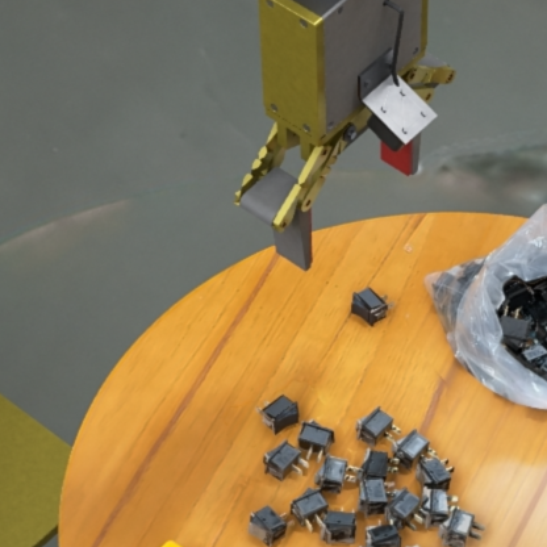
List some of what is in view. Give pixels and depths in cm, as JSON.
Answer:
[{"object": "switch", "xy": [362, 304], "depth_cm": 170.1}]

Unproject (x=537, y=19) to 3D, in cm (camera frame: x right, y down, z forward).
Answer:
(26.4, -25.5, 267.2)

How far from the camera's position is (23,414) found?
2006 mm

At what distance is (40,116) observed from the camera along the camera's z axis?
8.547ft

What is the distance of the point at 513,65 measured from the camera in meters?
2.632

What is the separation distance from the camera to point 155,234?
250.2cm

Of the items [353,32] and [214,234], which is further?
[214,234]

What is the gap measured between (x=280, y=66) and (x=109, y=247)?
110.9cm

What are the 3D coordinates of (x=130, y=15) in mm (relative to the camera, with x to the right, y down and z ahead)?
(-145, -262, 2692)

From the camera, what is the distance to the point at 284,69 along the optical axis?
4.587 ft

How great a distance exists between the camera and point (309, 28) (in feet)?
4.454

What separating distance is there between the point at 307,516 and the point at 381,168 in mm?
985

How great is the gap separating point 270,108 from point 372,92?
56 mm

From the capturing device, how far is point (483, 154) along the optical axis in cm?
255.6

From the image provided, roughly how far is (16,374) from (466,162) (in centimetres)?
48.6

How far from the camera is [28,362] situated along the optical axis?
2.408m

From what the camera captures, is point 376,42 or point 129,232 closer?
point 376,42
